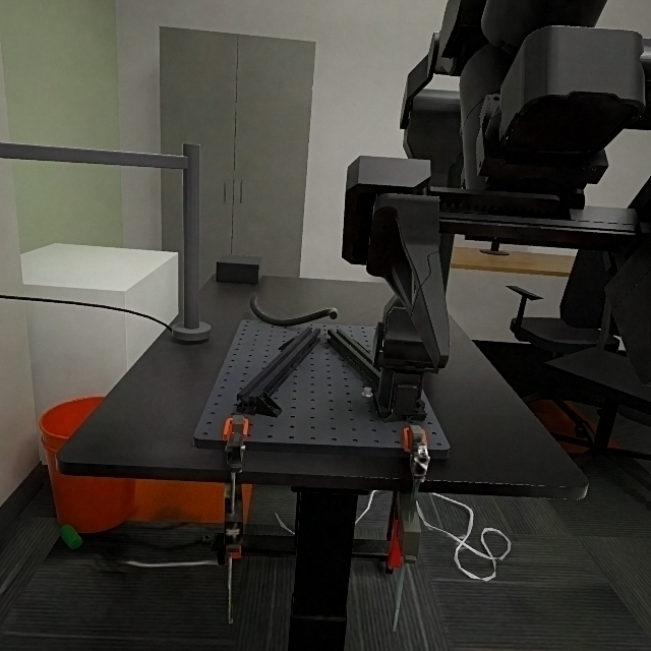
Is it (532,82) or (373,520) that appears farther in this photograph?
(373,520)

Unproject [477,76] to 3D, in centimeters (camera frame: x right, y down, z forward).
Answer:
(8.8, -14.4, 29.9)

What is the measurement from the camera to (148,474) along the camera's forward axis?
22.17 inches

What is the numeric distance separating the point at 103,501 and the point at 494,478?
5.030 ft

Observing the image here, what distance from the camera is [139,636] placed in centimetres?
138.9

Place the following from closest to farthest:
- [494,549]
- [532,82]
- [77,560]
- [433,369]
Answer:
[532,82] → [433,369] → [77,560] → [494,549]

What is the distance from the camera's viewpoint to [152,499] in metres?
1.941

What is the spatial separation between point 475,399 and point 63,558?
58.64 inches

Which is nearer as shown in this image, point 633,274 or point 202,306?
point 633,274

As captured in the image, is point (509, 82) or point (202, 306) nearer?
point (509, 82)

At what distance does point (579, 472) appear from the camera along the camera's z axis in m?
0.605

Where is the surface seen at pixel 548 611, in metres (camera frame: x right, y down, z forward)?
(0.682, 0.875, 1.580)

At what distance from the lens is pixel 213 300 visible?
1190 mm

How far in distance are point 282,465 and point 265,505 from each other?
4.898 ft

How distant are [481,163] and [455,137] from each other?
360mm

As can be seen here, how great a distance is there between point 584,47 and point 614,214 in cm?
9.1

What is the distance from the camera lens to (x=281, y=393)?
0.725 m

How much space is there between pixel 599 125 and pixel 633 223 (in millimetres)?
63

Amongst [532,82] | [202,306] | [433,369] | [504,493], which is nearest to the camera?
[532,82]

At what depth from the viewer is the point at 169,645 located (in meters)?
1.370

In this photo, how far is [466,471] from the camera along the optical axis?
1.941ft

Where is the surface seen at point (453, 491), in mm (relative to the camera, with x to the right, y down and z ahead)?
(142, 185, 575)

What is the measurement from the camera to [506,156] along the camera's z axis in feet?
0.818
